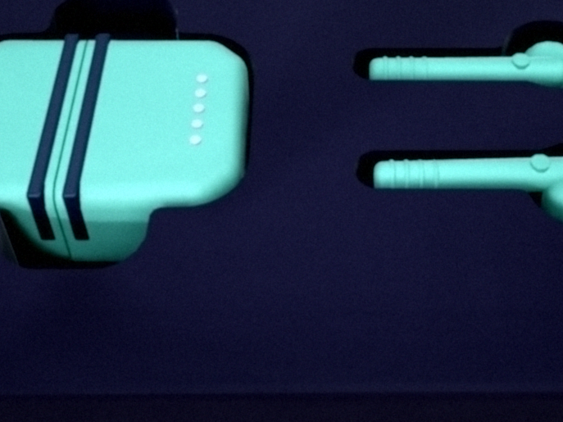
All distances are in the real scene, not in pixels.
The point at (186, 288) is how far from the point at (437, 6)?
Answer:
~84 millimeters
The point at (144, 62) is less than 90 millimeters from camera, true? (Y/N)
Answer:
N
What's the distance between the point at (315, 237) and the point at (144, 62)?
Answer:
~53 millimeters
Where along the depth axis is the point at (335, 163), counting from the camera?
Answer:
~173 millimeters
Kindly provide the distance between the point at (39, 147) and the point at (500, 8).
Answer:
~94 millimeters
Depth reading at the point at (315, 237)?
Answer:
~162 millimeters
What's the depth of the point at (500, 8) in this frame?
Answer:
~200 millimeters
The point at (186, 288) is it farther from camera than the point at (437, 6)? (Y/N)
Answer:
N
